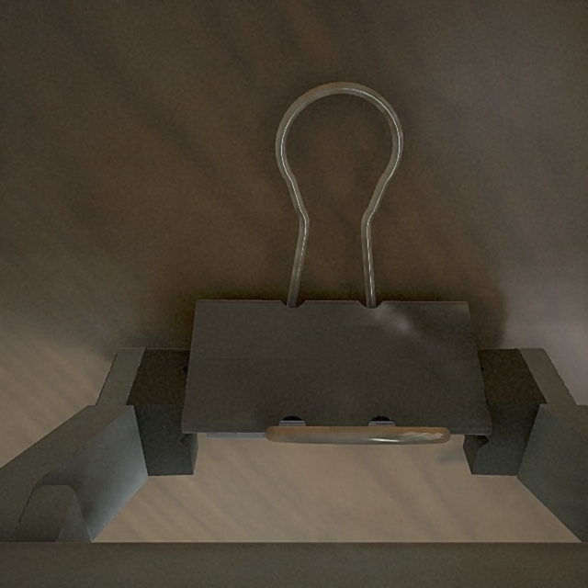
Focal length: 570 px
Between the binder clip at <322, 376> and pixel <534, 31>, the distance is 6.3 centimetres.
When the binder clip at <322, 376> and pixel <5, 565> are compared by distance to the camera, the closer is pixel <5, 565>.
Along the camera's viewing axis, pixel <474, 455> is 10.2 centimetres out.
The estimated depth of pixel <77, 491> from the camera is 8.8 centimetres.
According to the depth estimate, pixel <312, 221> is 10.4 centimetres from the camera.
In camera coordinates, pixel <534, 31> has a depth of 8.6 centimetres.
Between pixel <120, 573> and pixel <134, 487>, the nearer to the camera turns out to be pixel <120, 573>.
